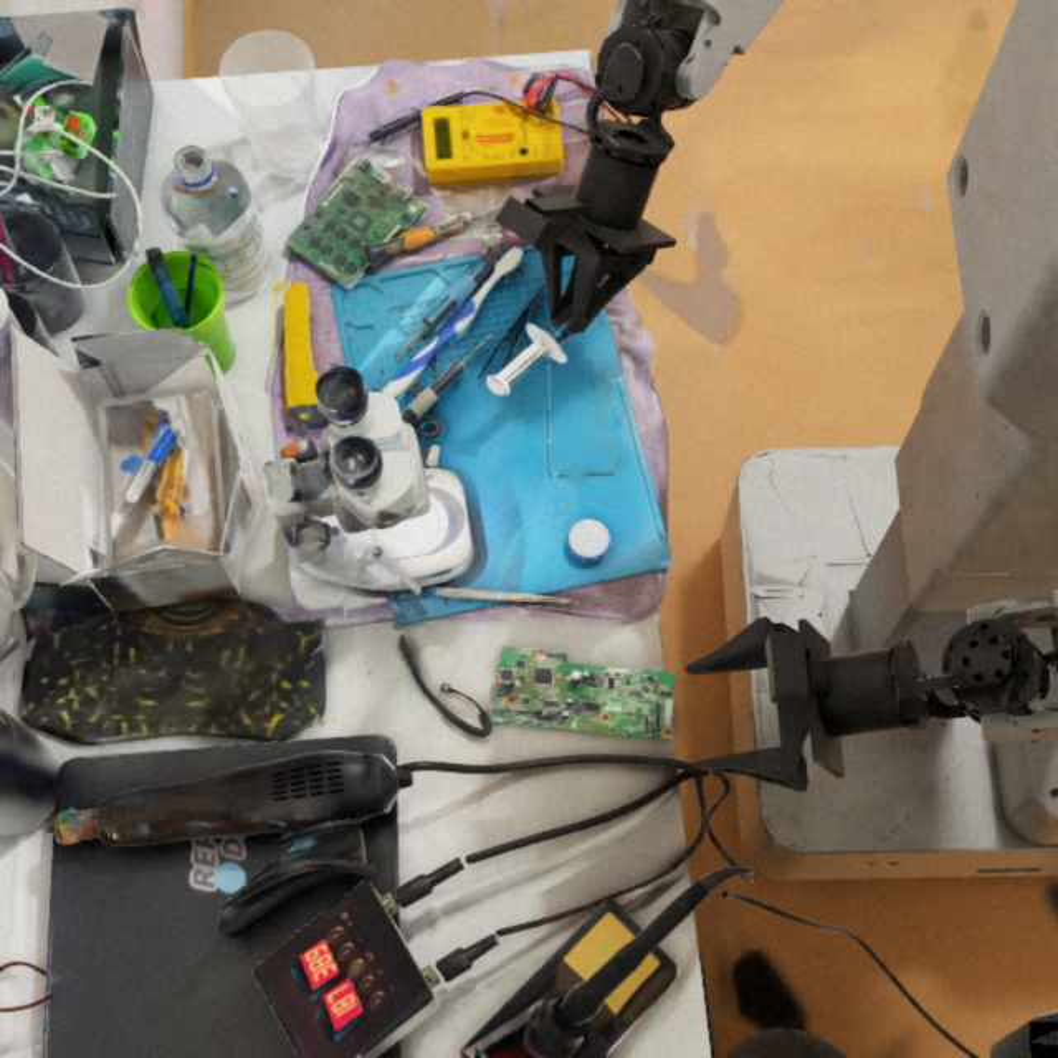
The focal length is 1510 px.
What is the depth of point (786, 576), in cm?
181.3
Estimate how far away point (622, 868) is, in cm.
115.4
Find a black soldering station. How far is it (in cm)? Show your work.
Position in the image: (341, 971)
Endpoints: (286, 1034), (404, 942)
Size in pixels = sqrt((404 - 286)^2 + (1034 - 942)^2) = 150 px
Actual size: about 9.9 cm
Distance = focal length * actual size / size in pixels = 1510 * 9.9 / 150 = 99.7 cm
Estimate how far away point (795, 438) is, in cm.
214.9
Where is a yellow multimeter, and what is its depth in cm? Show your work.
Position in the image: (458, 161)
Endpoints: (423, 147), (561, 135)
Size in pixels = sqrt((561 - 423)^2 + (147 - 135)^2) = 139 px
Actual size: about 12.5 cm
Distance = focal length * actual size / size in pixels = 1510 * 12.5 / 139 = 135.8 cm
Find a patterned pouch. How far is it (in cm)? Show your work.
Position in the image: (204, 693)
Endpoints: (25, 663), (325, 668)
Size in pixels = sqrt((325 - 25)^2 + (668 - 663)^2) = 300 px
Actual size: about 24.1 cm
Distance = focal length * actual size / size in pixels = 1510 * 24.1 / 300 = 121.3 cm
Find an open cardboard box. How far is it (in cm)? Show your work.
Position in the image: (45, 471)
Endpoints: (134, 330), (142, 608)
Size in pixels = sqrt((142 - 134)^2 + (608 - 330)^2) = 278 px
Actual size: about 22.0 cm
Distance = focal length * actual size / size in pixels = 1510 * 22.0 / 278 = 119.5 cm
